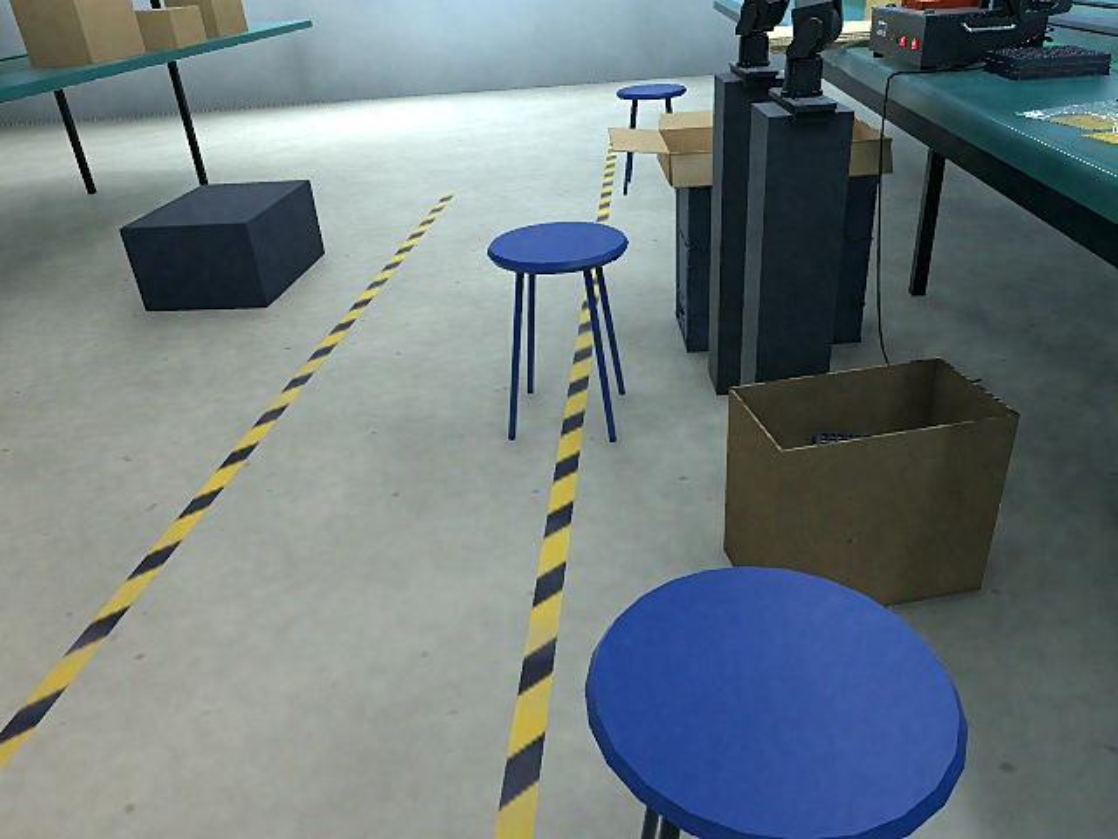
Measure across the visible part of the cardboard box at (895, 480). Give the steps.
Actual span ≈ 43.0 cm
Edge pixels: (727, 475), (1004, 484)
Apparent span = √((1004 - 727)² + (484 - 475)²) = 277 px
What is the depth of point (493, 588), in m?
1.52
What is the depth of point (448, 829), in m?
1.10
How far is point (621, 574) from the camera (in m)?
1.53
